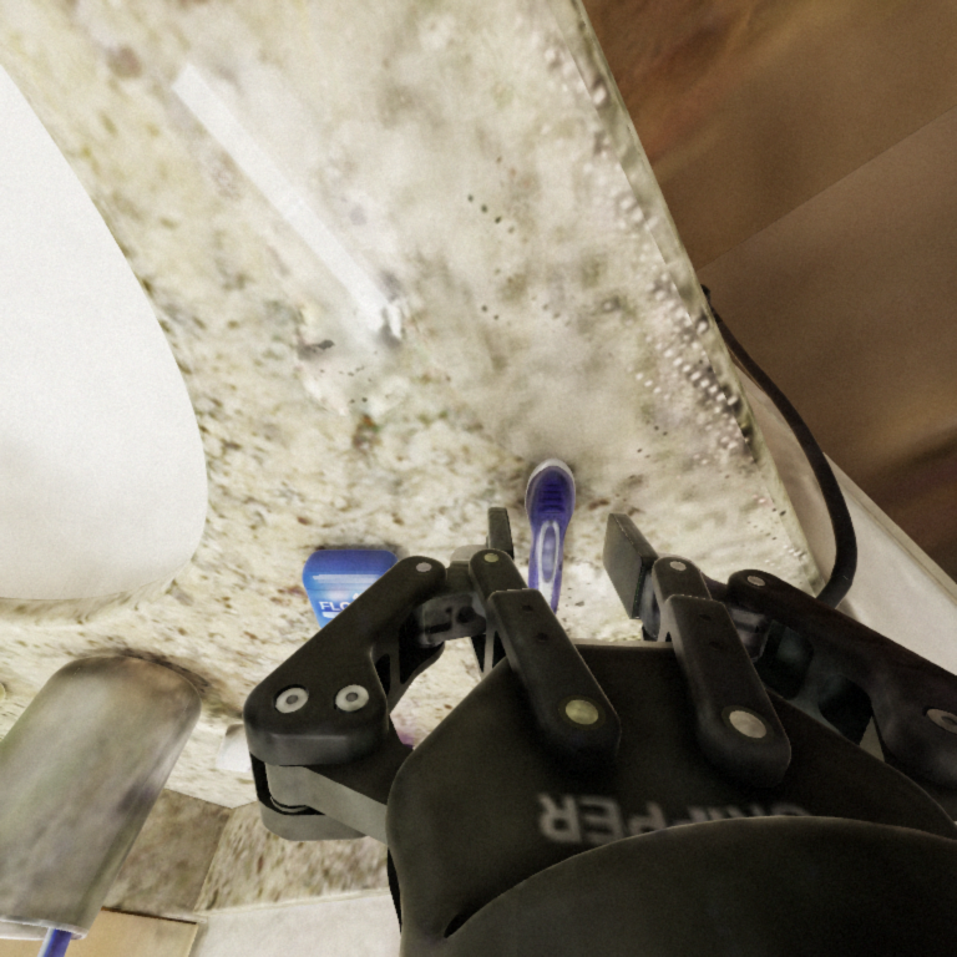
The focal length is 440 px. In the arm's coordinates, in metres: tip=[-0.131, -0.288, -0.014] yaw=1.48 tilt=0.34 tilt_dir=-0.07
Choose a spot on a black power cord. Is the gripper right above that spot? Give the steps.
Black power cord: at (829, 482)
Spot straight below the gripper: (553, 525)
Gap right in the image ≈ 0.155 m
Gap up in the image ≈ -0.020 m (measured parallel to the ground, though from here the point appears above the landing spot)
Image right, in the arm's axes = (cos(yaw), sin(yaw)) = (cos(1.48), sin(1.48)) = (0.091, 0.996)
Image up, in the arm's axes = (-sin(yaw), cos(yaw)) = (-0.996, 0.091)
Move = gap right · image right + gap up · image up = 0.155 · (0.091, 0.996) + (-0.020) · (-0.996, 0.091) = (0.034, 0.153) m
New position = tip + move = (-0.131, -0.288) + (0.034, 0.153) = (-0.097, -0.135) m
Distance to move = √(0.034² + 0.153²) = 0.157 m
Lined up (within 0.02 m)? 0.157 ≥ 0.02, so no
